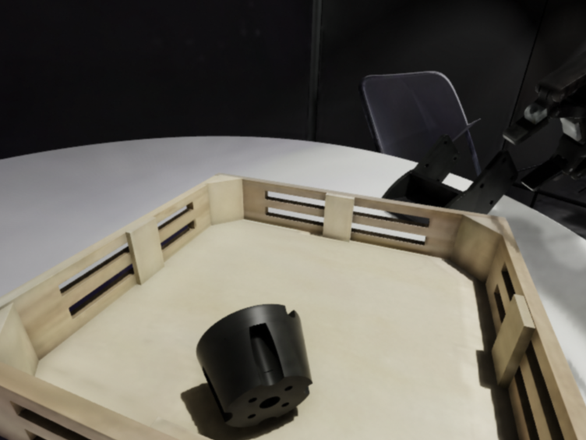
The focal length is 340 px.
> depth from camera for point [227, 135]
about 115.3 centimetres
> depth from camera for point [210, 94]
about 107.4 centimetres
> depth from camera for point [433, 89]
about 96.4 centimetres
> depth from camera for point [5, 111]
about 84.4 centimetres
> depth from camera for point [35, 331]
about 21.6 centimetres
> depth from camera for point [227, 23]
about 101.5 centimetres
